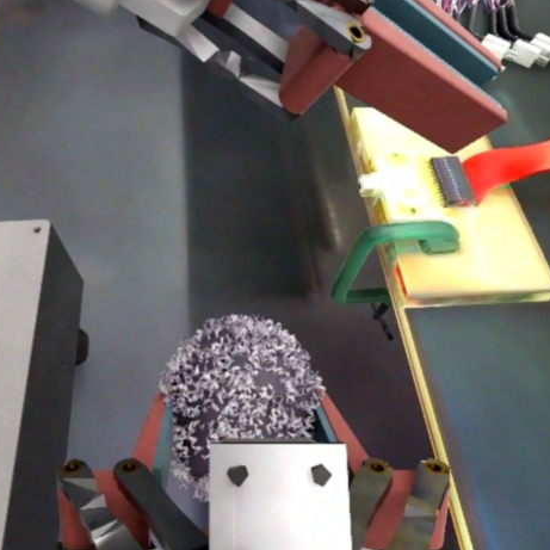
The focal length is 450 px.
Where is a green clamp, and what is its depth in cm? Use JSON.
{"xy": [444, 235], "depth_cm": 23.2}
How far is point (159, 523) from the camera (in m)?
0.121
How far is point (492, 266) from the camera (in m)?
0.236
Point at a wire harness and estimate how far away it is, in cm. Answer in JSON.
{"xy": [469, 25], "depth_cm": 33.8}
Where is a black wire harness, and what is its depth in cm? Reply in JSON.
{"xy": [513, 14], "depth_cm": 34.5}
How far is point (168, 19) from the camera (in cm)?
11.6
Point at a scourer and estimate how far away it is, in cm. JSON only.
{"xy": [255, 399], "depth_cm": 18.8}
